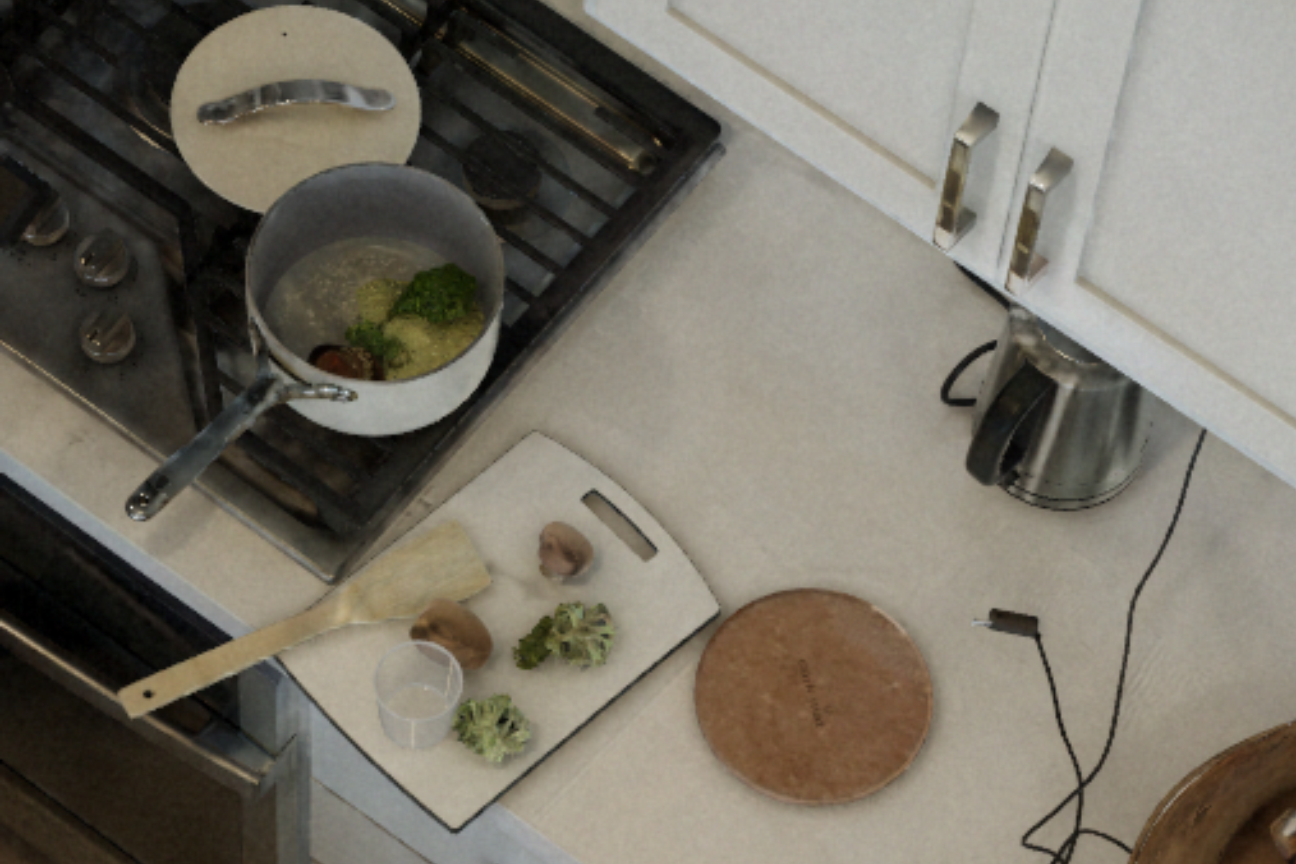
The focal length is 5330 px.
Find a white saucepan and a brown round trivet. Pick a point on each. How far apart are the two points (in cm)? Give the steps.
White saucepan: at (315, 259), depth ≈ 424.5 cm
Brown round trivet: at (821, 678), depth ≈ 415.8 cm
Offset across the image ≈ 52.1 cm
Depth offset = 424.5 − 415.8 = 8.7 cm
Distance = √(offset across the image² + depth offset²) = √(52.1² + 8.7²) = 52.8 cm
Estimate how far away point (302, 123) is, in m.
4.305
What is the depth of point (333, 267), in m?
4.248
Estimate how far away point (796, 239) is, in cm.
436.0
